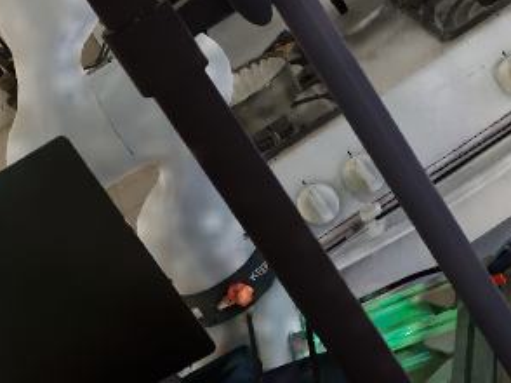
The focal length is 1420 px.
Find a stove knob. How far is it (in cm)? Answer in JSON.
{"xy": [315, 209], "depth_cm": 198.0}
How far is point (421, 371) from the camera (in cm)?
149.9
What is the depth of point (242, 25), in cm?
250.3
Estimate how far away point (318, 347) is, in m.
1.519
